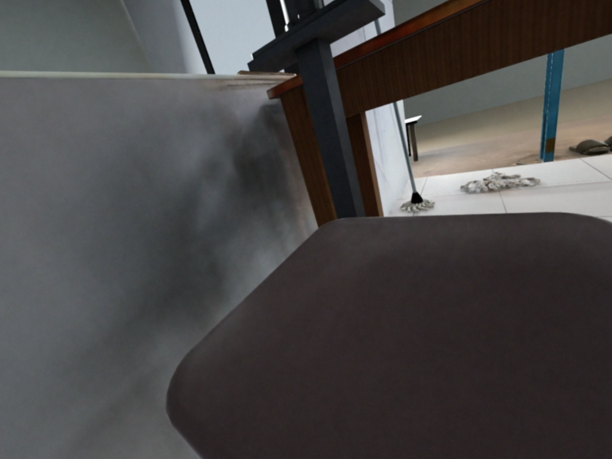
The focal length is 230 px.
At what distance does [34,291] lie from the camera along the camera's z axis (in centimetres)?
26.6

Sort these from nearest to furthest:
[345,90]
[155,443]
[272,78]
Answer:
[155,443]
[345,90]
[272,78]

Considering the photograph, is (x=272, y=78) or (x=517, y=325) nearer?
(x=517, y=325)

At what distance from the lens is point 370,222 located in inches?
11.59

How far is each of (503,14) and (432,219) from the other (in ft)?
1.085

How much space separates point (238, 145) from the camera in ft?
1.636

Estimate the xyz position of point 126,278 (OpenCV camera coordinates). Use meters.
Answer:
(-0.260, 0.070, 0.337)

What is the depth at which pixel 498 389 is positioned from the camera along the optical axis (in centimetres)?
10.6

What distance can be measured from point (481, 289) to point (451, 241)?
0.212 feet

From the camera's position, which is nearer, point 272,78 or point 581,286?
point 581,286

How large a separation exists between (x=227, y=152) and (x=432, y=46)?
410 millimetres

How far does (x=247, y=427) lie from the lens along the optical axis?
0.400 ft

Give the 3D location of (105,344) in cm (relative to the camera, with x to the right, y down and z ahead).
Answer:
(-27.2, 15.4, 31.8)

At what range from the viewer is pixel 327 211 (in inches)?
24.89

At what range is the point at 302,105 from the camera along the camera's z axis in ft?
1.723

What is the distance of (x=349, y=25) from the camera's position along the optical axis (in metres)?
0.326

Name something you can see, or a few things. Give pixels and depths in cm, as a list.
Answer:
- mop (419,201): 135.4 cm

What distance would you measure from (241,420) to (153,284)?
316 millimetres
